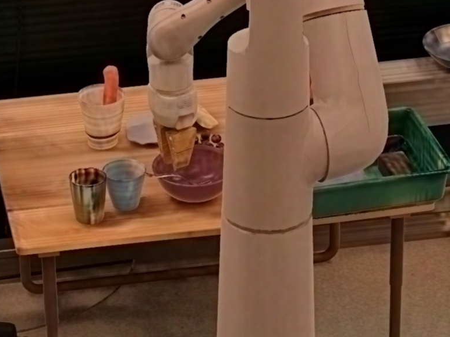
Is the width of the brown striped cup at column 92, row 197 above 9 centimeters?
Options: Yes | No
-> No
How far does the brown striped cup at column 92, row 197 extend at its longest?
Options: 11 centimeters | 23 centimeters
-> 11 centimeters
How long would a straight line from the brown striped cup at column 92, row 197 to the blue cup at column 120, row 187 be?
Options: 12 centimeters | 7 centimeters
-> 7 centimeters
